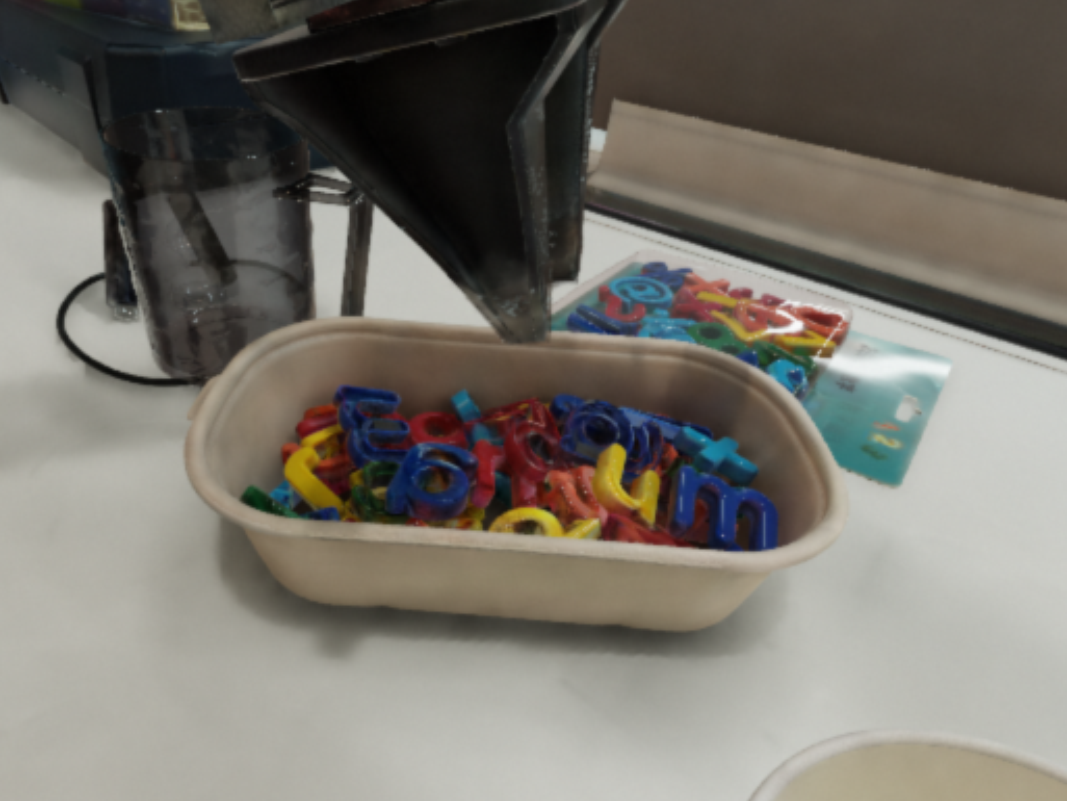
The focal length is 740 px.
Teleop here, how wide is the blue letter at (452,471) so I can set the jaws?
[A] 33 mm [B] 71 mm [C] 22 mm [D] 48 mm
C
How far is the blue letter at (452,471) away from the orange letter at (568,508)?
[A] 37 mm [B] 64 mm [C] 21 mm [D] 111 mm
A
